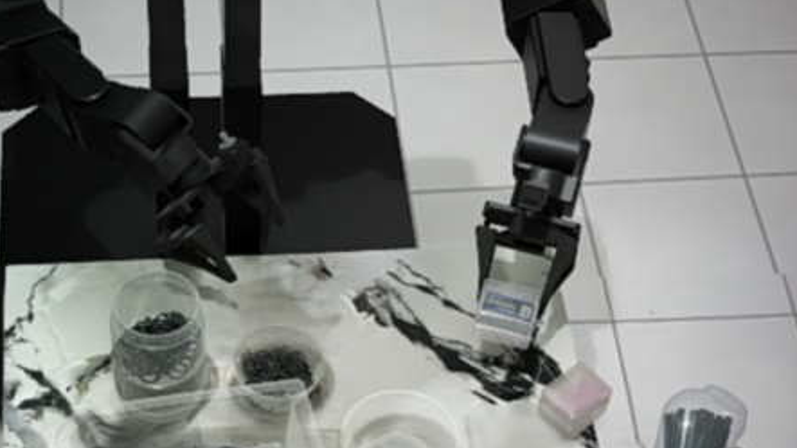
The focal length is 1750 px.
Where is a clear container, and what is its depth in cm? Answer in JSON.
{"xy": [143, 357], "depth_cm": 169.4}
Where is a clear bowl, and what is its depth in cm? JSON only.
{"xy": [414, 447], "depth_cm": 178.4}
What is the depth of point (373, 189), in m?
2.625
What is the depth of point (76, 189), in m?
2.595
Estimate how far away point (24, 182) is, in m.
2.599
